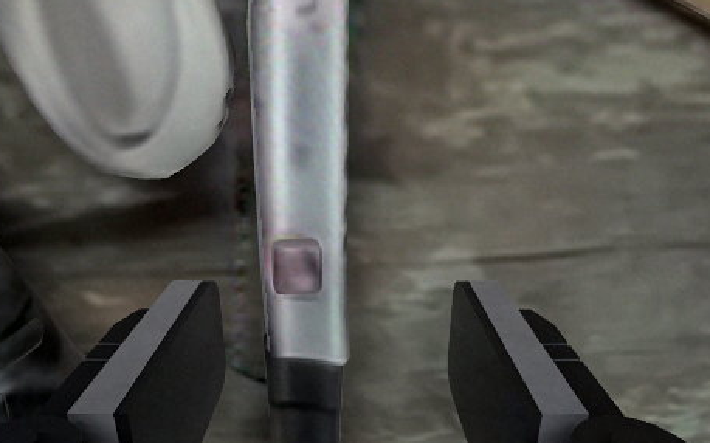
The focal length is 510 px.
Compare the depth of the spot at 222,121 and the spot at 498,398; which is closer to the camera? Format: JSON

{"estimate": "spot at 498,398"}

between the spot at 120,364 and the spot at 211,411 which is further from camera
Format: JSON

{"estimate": "spot at 211,411"}

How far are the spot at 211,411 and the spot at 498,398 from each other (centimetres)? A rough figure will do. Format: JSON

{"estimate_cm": 5}

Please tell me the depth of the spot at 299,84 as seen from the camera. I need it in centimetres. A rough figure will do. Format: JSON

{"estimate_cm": 8}

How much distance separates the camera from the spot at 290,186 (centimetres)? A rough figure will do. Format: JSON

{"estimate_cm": 9}

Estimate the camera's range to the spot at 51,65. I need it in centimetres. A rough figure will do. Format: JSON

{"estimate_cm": 7}

